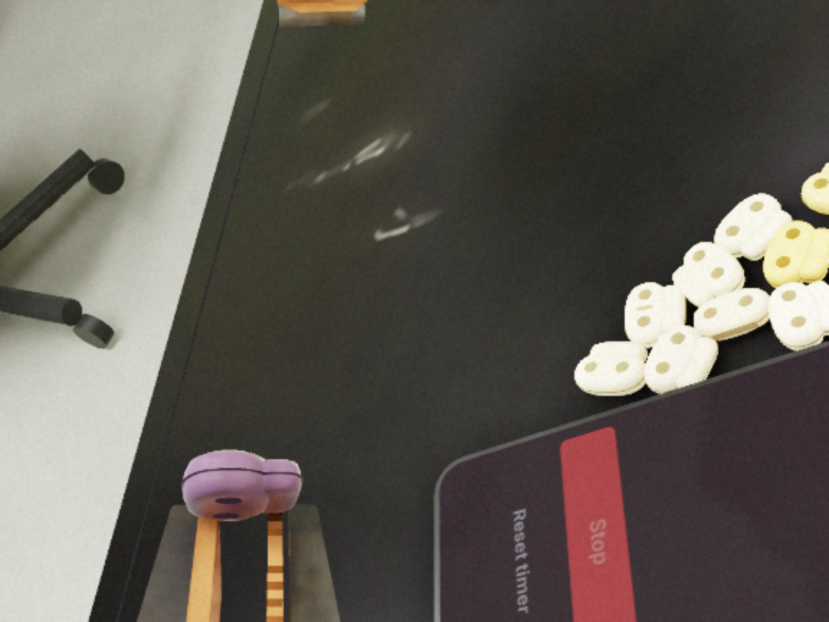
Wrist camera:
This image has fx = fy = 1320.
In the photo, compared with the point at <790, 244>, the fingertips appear lower.
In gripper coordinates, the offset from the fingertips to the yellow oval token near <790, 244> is 136mm right, 1mm up and 154mm forward.
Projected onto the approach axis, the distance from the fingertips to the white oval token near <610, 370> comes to 153mm.
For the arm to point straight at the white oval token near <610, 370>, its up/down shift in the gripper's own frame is 33mm down.
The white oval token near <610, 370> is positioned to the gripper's right.
